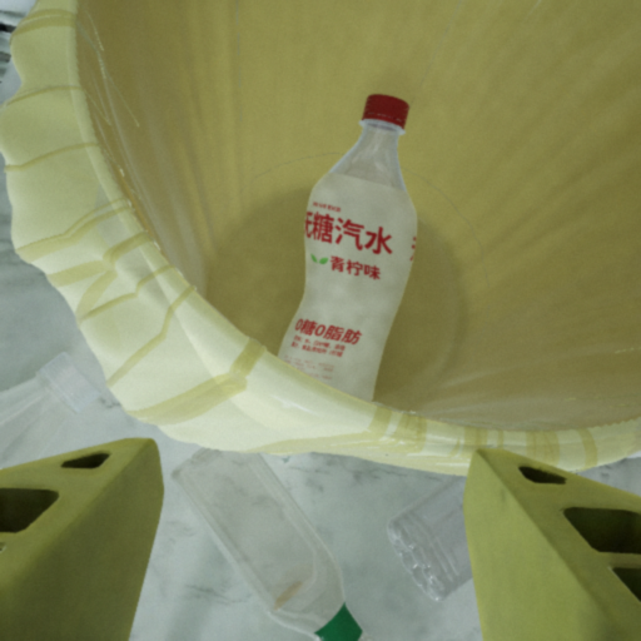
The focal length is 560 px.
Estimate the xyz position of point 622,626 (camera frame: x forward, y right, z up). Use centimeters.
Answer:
(4.8, 2.6, -2.6)

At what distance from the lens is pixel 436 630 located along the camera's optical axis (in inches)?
16.11

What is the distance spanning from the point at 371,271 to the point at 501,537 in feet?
0.99

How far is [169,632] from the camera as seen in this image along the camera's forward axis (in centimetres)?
38.2

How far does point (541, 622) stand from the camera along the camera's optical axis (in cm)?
6.3

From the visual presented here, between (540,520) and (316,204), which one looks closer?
(540,520)

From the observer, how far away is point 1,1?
49.8 cm

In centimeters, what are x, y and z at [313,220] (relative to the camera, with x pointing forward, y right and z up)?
(36.8, -0.5, 6.5)

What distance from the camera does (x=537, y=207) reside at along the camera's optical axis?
0.38 metres

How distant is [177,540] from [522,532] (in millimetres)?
375

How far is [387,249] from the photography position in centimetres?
37.5

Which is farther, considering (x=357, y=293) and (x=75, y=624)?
(x=357, y=293)

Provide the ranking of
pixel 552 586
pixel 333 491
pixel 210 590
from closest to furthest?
pixel 552 586 < pixel 210 590 < pixel 333 491

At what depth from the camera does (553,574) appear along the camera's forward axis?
0.198 feet

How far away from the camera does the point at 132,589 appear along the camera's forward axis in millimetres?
82

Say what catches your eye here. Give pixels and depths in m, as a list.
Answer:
- clear plastic bottle (277,558): 0.353 m

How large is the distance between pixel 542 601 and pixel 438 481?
392mm
